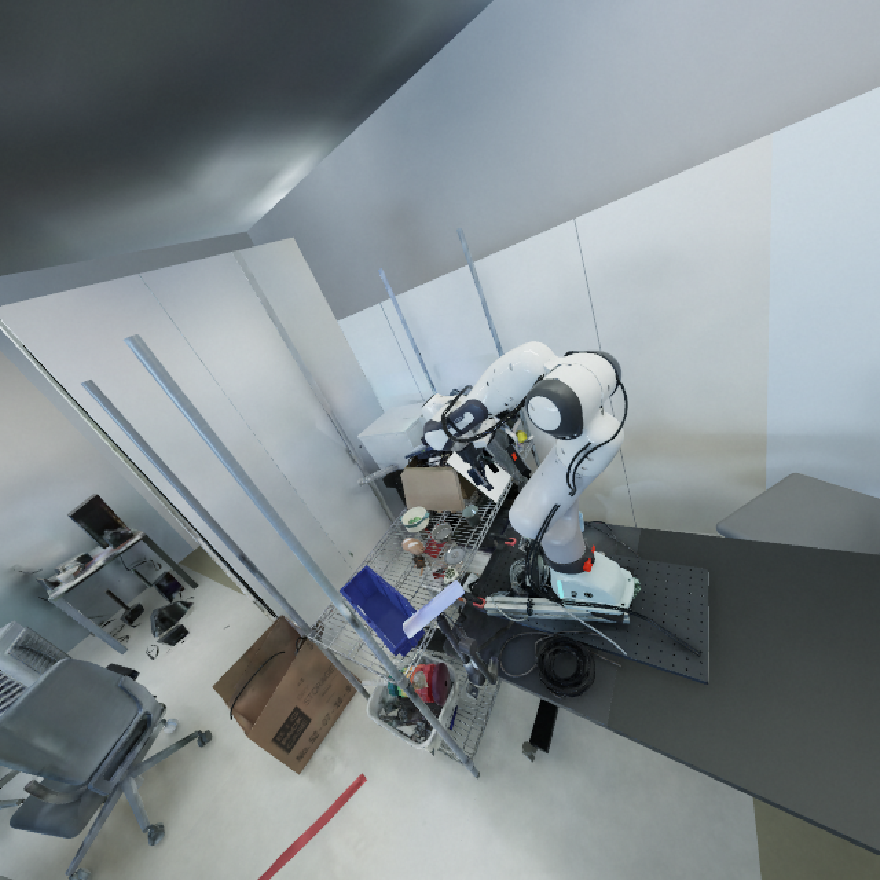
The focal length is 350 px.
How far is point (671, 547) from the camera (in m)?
1.057
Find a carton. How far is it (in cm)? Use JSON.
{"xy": [305, 686], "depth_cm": 166.1}
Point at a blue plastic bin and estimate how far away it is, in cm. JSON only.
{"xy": [360, 591], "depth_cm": 137.3}
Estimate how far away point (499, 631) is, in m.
1.035
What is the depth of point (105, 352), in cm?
143.0
